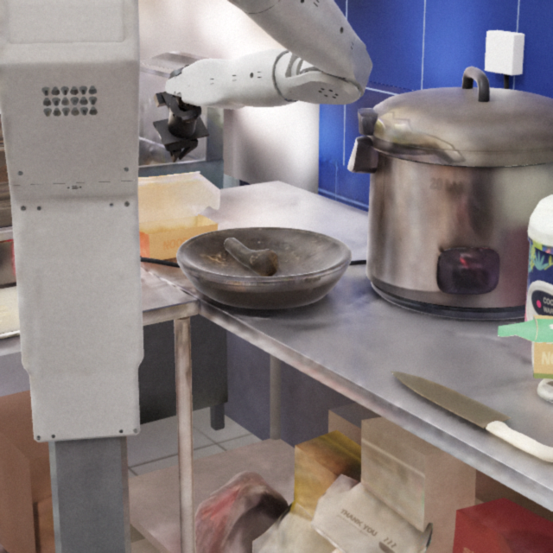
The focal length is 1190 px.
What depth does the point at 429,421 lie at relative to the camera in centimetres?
182.3

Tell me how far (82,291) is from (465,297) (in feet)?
2.572

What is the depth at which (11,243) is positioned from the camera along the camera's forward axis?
2.364 metres

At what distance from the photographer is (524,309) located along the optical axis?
7.393 feet

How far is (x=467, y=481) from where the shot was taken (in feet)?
7.165

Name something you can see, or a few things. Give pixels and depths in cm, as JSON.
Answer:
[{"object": "stone pestle", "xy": [265, 263], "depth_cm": 237.7}, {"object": "large white handled knife", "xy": [425, 387], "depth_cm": 191.4}]

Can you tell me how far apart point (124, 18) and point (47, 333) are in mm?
526

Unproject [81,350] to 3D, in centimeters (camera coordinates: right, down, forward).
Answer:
(-29.8, 11.3, 181.6)

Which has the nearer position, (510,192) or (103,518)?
(103,518)

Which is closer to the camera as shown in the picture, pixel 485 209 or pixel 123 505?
pixel 123 505

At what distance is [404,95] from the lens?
2.344m

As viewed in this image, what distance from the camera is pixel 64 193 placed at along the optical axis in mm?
1731

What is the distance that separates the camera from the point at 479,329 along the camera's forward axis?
2.207 metres

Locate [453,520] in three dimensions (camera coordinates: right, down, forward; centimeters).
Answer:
(32.6, 45.0, 219.1)

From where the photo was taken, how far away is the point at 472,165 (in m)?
2.146

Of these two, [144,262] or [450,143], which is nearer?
[450,143]

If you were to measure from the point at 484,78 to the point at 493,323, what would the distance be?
18.17 inches

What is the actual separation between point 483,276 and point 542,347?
0.360 m
